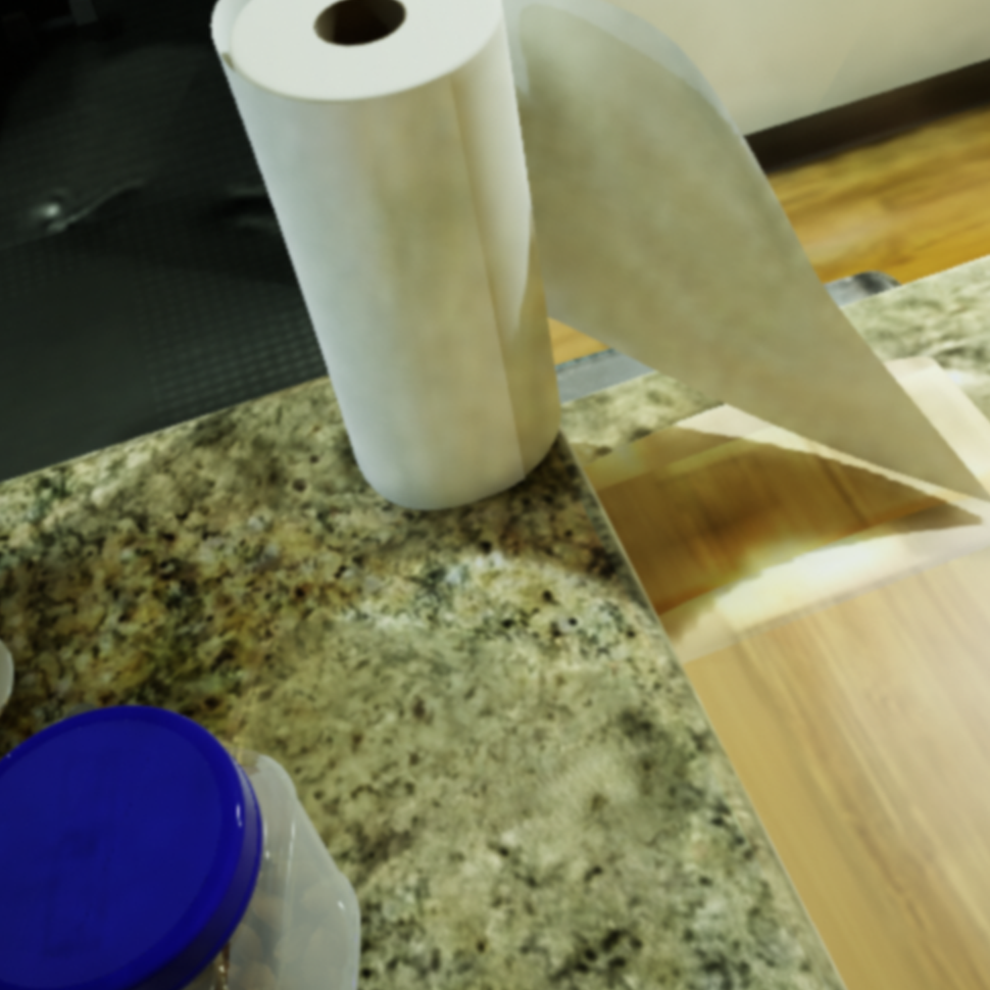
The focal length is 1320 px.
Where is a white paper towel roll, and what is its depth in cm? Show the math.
Position in the image: (624, 173)
Endpoints: (345, 427), (750, 149)
Apparent span = √((750 − 345)² + (427 − 149)²) = 491 px
Actual span ≈ 26.6 cm
Distance from the camera = focal length × actual span ÷ apparent span = 1320 × 26.6 ÷ 491 = 71.5 cm
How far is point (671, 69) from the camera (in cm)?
66.0
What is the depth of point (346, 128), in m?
0.57
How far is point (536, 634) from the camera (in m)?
0.71
